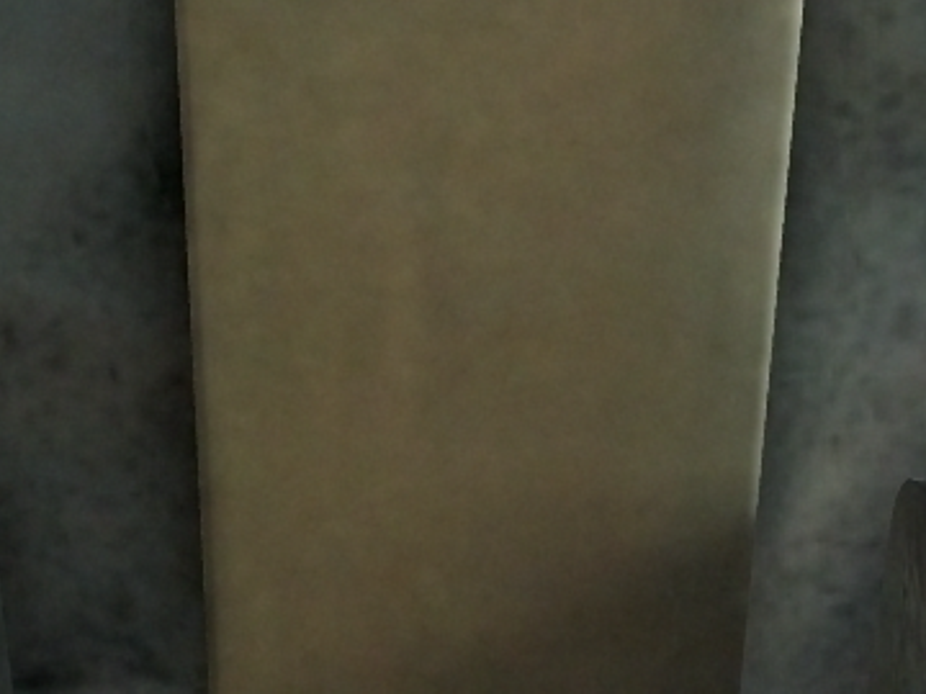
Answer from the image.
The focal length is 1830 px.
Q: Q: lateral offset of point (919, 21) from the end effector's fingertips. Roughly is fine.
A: For point (919, 21): 1 in to the right.
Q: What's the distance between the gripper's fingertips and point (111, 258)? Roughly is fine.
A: About 1 in from point (111, 258).
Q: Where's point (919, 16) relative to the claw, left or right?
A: Right!
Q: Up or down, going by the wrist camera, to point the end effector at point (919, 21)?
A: Head up to aim at point (919, 21).
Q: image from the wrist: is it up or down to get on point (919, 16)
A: Move the hand up.
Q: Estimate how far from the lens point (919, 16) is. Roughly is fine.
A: Estimated at 3 in.
